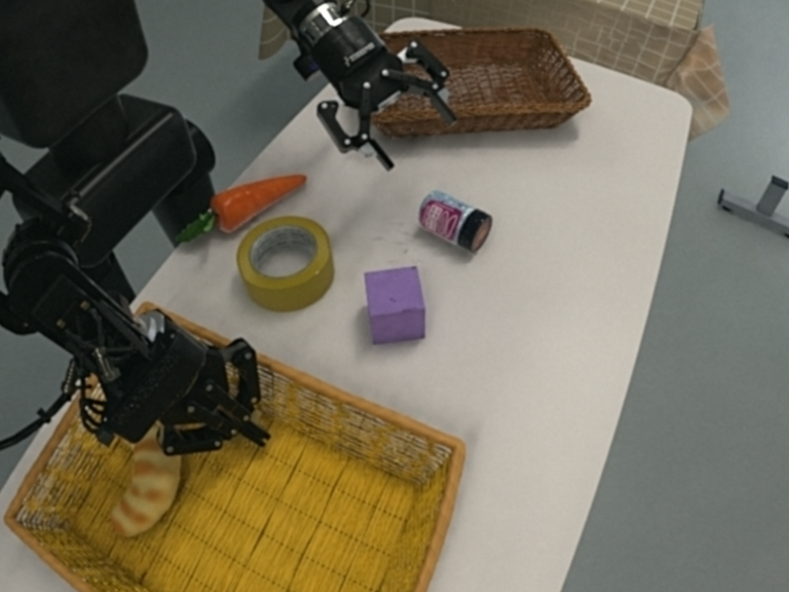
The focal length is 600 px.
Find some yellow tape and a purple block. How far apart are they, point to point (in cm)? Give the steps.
Yellow tape: pixel (314, 284), depth: about 65.7 cm
Purple block: pixel (396, 294), depth: about 62.0 cm
Difference in the image plane: about 9.6 cm
Depth difference = 65.7 - 62.0 = 3.7 cm
Distance = sqrt(difference in the image plane^2 + depth difference^2) = sqrt(9.6^2 + 3.7^2) = 10.3 cm
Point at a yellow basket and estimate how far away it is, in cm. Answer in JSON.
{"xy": [253, 562], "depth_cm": 50.6}
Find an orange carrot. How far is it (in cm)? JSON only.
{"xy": [246, 200], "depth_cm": 71.7}
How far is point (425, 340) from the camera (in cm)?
65.8
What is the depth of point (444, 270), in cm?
71.5
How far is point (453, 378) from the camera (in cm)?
63.3
